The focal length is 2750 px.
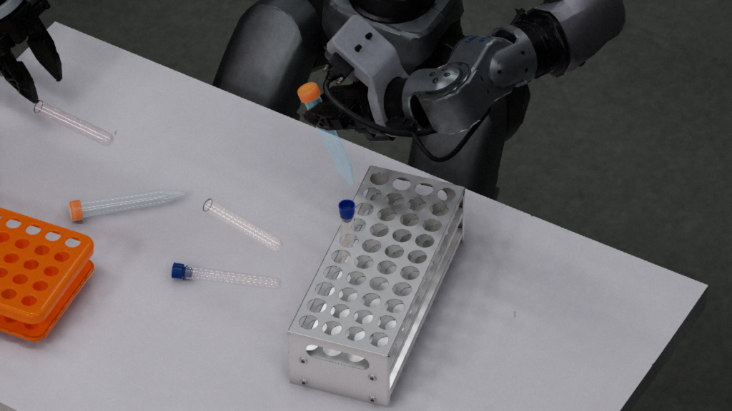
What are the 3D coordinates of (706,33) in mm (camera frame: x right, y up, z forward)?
(500, 254, 4042)

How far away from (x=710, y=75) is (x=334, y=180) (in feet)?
4.063

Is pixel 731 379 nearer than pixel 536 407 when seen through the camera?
No

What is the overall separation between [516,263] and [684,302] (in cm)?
17.5

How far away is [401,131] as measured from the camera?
2552 mm

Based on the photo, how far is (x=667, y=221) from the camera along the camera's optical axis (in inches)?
148.29

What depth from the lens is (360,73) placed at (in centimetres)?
256.7

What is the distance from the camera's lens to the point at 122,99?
295.8 cm

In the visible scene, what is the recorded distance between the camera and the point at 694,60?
4.000 m

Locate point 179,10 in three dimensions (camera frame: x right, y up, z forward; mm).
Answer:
(-277, 290, 4080)

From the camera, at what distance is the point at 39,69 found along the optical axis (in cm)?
299.4

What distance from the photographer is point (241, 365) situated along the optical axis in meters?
2.682

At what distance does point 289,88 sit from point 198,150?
0.519ft

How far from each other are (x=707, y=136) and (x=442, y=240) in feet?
4.117

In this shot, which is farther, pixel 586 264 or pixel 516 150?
pixel 516 150

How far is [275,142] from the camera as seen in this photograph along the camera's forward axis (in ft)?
9.545

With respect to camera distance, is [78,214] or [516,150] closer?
[78,214]
